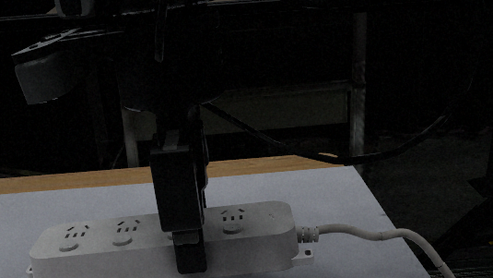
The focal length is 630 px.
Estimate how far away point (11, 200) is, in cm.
72.1
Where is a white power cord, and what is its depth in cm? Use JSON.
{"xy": [444, 268], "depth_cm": 49.9}
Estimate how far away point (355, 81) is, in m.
2.008
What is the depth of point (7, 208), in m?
0.703
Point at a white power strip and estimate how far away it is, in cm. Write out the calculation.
Pixel: (245, 240)
Opposite edges: (30, 260), (318, 231)
Size in the image = √((318 − 30)² + (260 − 231)²) = 289 px
Real size ≈ 21.8 cm
Distance = focal length × real size ÷ size in the image = 630 × 21.8 ÷ 289 = 47.5 cm
